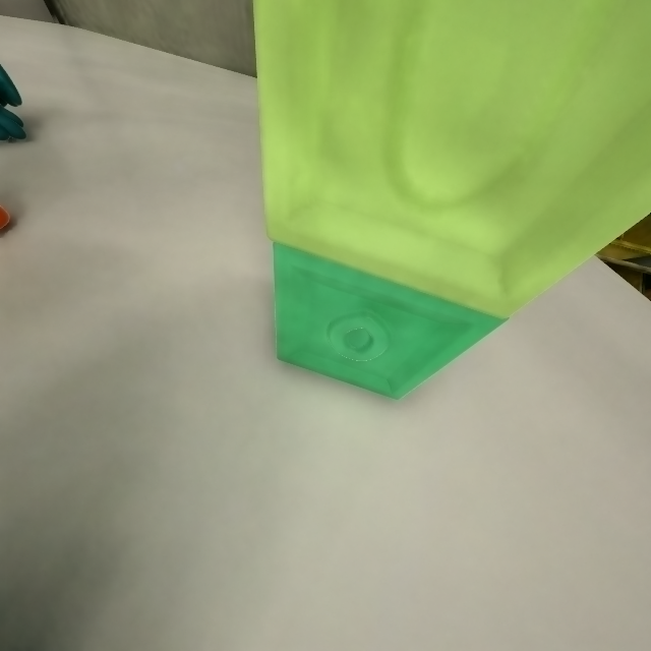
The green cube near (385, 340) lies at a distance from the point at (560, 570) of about 88 millimeters.
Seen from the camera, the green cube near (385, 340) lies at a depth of 59 millimeters.
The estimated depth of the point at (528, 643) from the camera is 52 millimeters.
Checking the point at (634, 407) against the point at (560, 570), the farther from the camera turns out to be the point at (634, 407).
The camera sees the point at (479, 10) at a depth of 19 millimeters.
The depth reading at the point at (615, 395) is 108 millimeters.
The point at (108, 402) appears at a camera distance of 67 millimeters.
